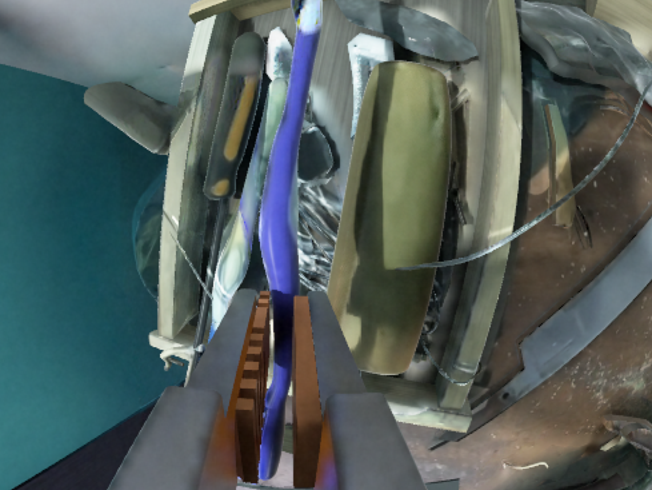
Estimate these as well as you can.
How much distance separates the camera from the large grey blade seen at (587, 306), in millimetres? 121 mm.
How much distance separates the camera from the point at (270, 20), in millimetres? 145 mm.
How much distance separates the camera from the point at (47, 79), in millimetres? 343 mm.
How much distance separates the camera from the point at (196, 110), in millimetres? 130 mm.
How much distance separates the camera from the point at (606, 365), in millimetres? 120 mm.
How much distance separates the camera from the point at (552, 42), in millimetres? 91 mm.
